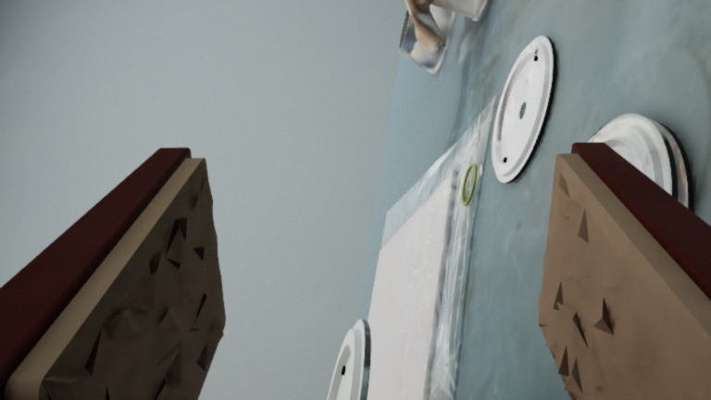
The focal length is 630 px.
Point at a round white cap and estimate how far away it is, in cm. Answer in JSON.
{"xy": [516, 138], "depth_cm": 39.8}
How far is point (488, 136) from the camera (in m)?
0.47
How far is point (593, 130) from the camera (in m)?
0.29
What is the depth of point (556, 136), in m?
0.34
